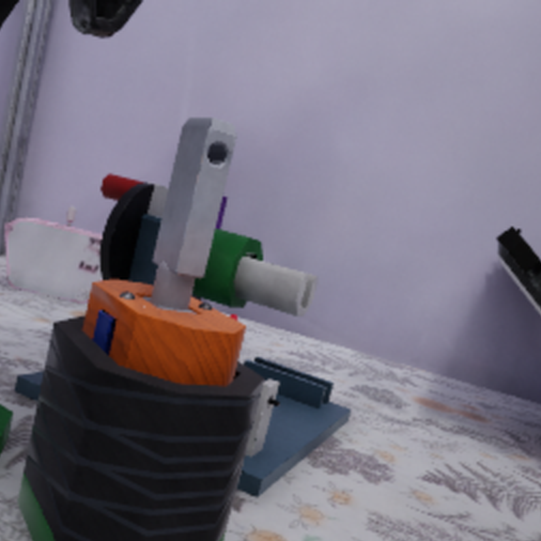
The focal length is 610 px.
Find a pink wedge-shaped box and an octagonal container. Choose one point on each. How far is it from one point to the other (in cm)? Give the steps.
Pink wedge-shaped box: at (69, 261), depth ~ 65.7 cm
Octagonal container: at (112, 477), depth ~ 20.0 cm
Gap in the image plane ~ 19.5 cm
Depth gap = 65.7 - 20.0 = 45.7 cm
Distance = sqrt(gap in the image plane**2 + depth gap**2) = sqrt(19.5**2 + 45.7**2) = 49.7 cm
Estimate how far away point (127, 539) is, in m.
0.20
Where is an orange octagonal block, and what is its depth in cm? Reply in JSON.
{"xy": [178, 341], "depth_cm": 20.3}
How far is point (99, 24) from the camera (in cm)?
17.9
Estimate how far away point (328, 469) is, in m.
0.38
